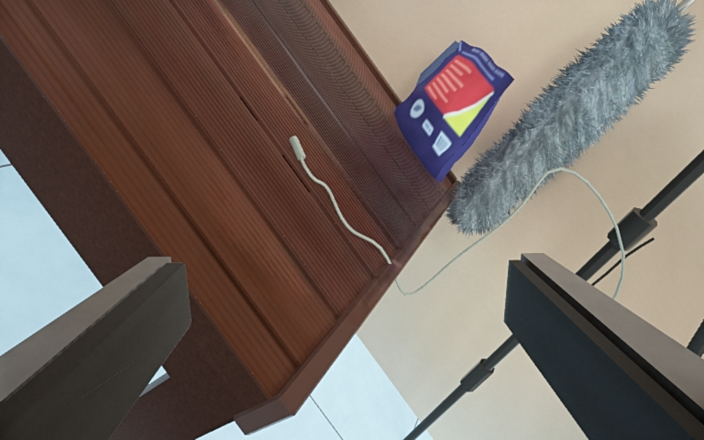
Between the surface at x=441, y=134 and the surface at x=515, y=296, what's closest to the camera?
That would be the surface at x=515, y=296.

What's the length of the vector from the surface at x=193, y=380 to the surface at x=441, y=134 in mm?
Around 488 mm.

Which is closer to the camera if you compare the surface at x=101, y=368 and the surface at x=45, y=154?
The surface at x=101, y=368 is closer to the camera.

